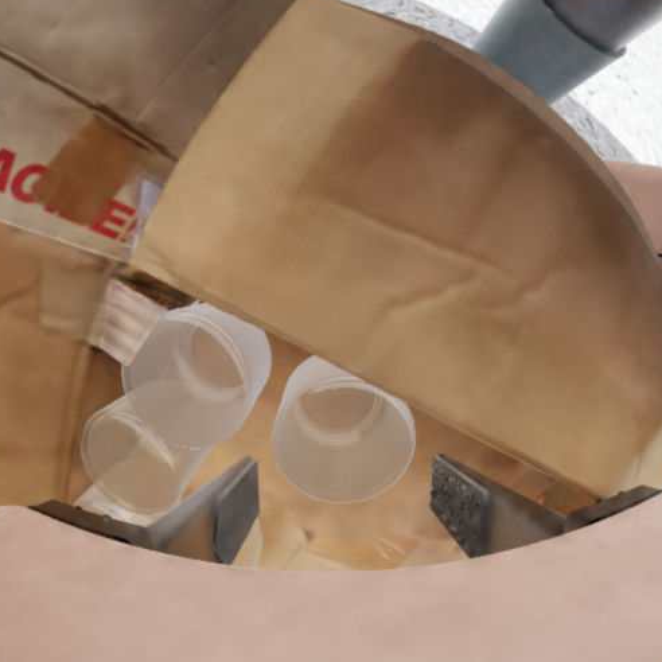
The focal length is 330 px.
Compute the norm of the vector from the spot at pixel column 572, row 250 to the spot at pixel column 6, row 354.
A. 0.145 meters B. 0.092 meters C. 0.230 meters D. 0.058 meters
C
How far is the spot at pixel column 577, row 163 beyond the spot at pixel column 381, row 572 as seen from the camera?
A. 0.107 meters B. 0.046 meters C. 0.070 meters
C
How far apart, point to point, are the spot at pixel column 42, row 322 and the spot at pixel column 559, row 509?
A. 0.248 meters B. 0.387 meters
B
